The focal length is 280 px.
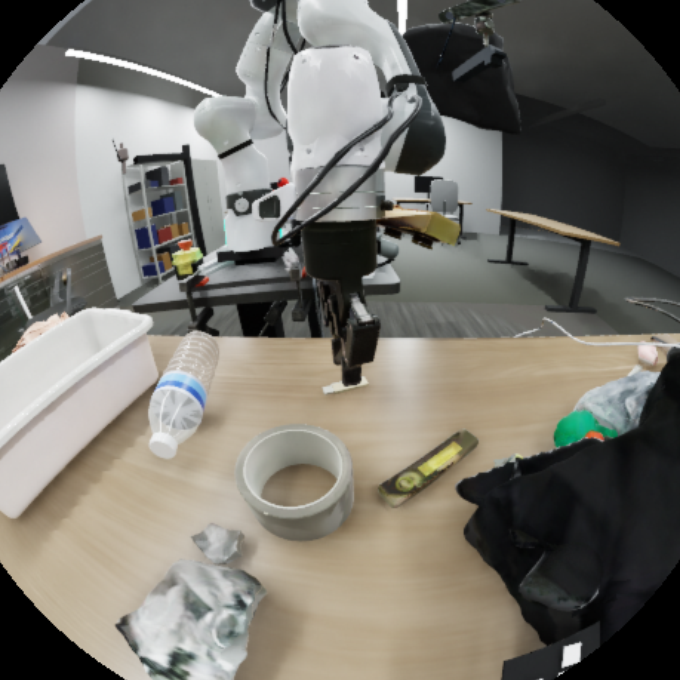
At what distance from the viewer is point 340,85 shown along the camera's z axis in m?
0.159

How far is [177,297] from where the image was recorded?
1.809 ft

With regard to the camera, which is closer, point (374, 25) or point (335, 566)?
point (335, 566)

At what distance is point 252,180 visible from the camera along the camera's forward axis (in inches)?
21.71

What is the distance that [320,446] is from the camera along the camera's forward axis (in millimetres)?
229

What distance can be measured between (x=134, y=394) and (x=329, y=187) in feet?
1.171

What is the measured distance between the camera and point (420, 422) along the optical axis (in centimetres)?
28.9

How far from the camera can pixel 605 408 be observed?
7.61 inches

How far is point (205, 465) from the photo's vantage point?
0.245 m

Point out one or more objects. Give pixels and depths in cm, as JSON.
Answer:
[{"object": "white bin", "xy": [64, 397], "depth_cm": 20.8}, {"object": "dark flat bar", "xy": [396, 495], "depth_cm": 20.5}, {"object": "plastic water bottle", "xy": [184, 393], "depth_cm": 26.1}, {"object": "crumpled silver wrapper", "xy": [215, 611], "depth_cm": 9.5}, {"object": "grey duct tape roll", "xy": [283, 522], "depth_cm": 16.2}]

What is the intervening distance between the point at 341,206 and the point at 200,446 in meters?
0.274

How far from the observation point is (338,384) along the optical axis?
1.141 ft

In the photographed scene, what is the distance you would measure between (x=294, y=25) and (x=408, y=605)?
0.825 m

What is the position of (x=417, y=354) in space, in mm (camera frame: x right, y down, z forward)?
(112, 22, 403)

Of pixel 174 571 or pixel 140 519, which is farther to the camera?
pixel 140 519

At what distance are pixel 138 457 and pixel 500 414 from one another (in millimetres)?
411

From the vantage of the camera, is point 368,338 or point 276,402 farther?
point 276,402

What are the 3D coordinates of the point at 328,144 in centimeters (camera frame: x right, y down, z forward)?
(-0.9, -15.4, 18.8)
